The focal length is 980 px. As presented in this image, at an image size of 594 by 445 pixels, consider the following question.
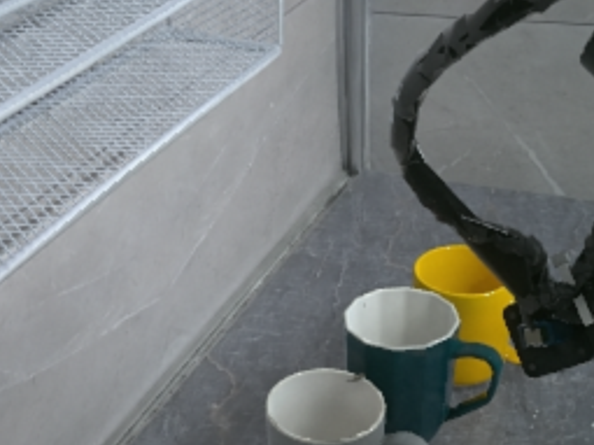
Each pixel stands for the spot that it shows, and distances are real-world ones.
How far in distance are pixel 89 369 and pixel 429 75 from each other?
58.5 cm

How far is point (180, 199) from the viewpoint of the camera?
2.922ft

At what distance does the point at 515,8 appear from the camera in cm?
23.0

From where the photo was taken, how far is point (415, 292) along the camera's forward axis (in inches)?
30.29

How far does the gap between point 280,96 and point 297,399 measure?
45.0 centimetres

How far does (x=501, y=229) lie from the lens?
344 millimetres

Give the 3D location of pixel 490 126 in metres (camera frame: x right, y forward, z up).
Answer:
(0.230, 1.210, 0.113)

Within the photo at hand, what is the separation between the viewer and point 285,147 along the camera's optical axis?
109.7 cm

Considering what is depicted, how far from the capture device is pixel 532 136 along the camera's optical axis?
3.924 ft

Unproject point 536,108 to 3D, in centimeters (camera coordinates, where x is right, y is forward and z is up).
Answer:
(27.7, 117.9, 13.1)

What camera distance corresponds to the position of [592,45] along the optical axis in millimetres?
306

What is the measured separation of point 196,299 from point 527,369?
0.57 meters

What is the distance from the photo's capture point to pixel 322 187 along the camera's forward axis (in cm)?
121.5
